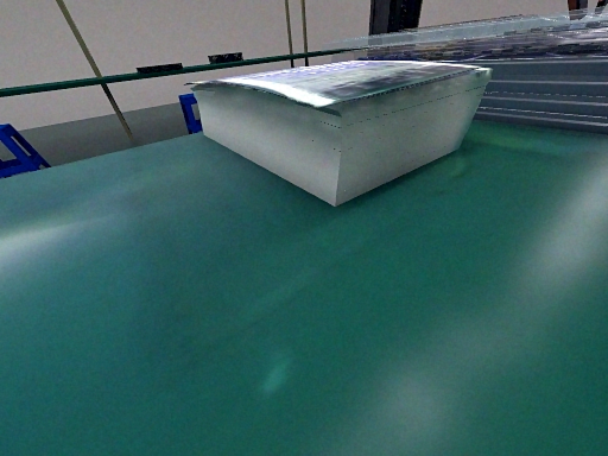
camera-nearest of the grey tray at column 518, row 121 and pixel column 146, row 359:
pixel column 146, row 359
the clear plastic tray at column 590, row 20 distance from lens (inches):
6.0
pixel column 394, row 419 z-depth (inches):
2.3
closer to camera (pixel column 185, row 401 vs pixel column 602, row 246):
pixel column 185, row 401
